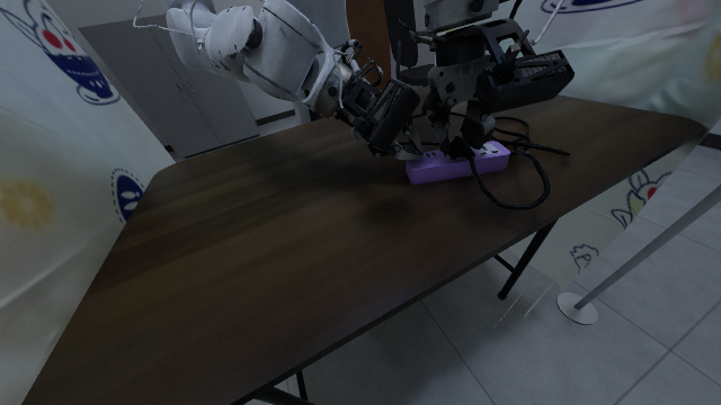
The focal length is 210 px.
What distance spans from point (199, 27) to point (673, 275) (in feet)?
5.77

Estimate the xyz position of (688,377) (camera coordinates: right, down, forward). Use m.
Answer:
(1.004, 0.535, 0.654)

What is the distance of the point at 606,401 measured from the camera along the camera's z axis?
25.29 inches

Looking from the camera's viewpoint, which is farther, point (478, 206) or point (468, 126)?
point (468, 126)

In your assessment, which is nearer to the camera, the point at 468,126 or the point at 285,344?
the point at 285,344

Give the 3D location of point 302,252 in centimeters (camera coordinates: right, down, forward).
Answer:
(-7.9, 6.8, 29.0)

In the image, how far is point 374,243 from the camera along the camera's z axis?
28.4 centimetres

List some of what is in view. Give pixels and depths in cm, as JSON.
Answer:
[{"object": "black power cord", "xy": [478, 178], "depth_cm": 28.2}]

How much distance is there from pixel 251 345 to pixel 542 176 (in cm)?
36.9

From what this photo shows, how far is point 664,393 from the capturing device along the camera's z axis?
2.092 feet

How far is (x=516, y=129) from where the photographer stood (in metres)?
0.45

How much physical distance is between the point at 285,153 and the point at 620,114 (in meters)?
0.72

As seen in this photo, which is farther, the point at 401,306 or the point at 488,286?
the point at 488,286

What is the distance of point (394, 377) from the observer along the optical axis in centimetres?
75.4

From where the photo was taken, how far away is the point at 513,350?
30.02 inches

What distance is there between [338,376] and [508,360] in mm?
602

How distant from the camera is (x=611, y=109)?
17.97 inches

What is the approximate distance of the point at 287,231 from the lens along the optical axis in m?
0.32
